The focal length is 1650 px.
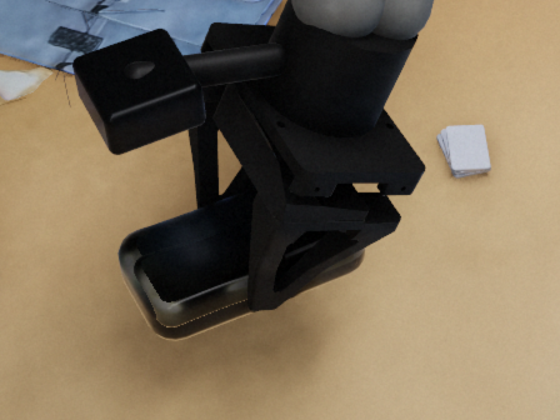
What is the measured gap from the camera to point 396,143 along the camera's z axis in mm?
713

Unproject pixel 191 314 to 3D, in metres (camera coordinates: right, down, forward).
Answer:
(-0.039, 0.047, 0.742)

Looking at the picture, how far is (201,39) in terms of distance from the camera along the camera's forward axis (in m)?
0.958

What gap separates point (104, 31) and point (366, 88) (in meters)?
0.318

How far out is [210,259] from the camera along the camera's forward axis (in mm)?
752

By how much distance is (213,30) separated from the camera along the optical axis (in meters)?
0.728

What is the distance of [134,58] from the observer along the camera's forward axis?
0.666 metres

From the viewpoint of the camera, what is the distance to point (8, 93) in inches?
36.70

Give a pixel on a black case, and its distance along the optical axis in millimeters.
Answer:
(159, 266), 748 millimeters

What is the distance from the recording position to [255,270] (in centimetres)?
72.6

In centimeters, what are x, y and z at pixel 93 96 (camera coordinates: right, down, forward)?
(-7.4, -4.5, 65.5)

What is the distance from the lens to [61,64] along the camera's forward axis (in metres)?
0.948

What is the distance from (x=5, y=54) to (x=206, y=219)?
24.2cm
